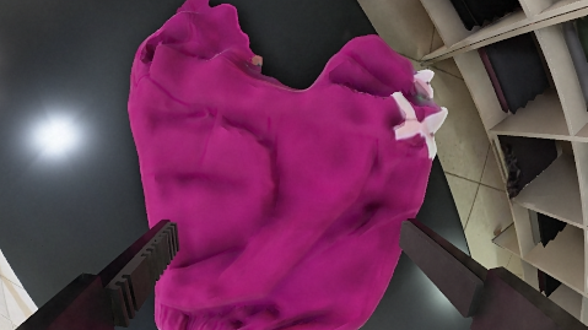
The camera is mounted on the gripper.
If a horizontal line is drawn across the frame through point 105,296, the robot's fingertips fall above it.
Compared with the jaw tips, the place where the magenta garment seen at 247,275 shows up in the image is lower.
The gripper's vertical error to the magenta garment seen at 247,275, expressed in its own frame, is 1.1 inches down.
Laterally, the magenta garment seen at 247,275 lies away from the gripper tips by 0.8 inches to the left.
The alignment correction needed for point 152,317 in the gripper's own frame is 3.6 inches to the left and 3.4 inches down.
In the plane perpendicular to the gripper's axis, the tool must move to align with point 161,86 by 2.4 inches to the left and 2.5 inches up.
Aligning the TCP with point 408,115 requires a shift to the right.
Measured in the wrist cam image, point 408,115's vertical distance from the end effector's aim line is 1.9 inches up.
